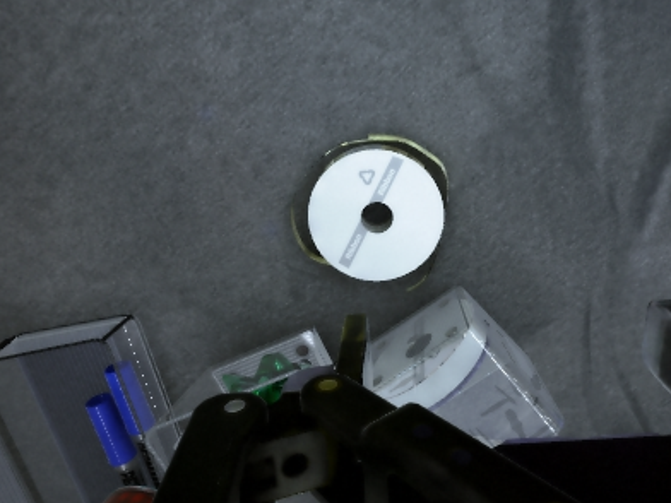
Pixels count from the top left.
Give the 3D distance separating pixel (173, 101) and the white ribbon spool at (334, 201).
About 11.0 centimetres.
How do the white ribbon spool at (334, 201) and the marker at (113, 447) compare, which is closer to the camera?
The white ribbon spool is closer to the camera.
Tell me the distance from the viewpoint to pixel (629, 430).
36.9 centimetres or so.
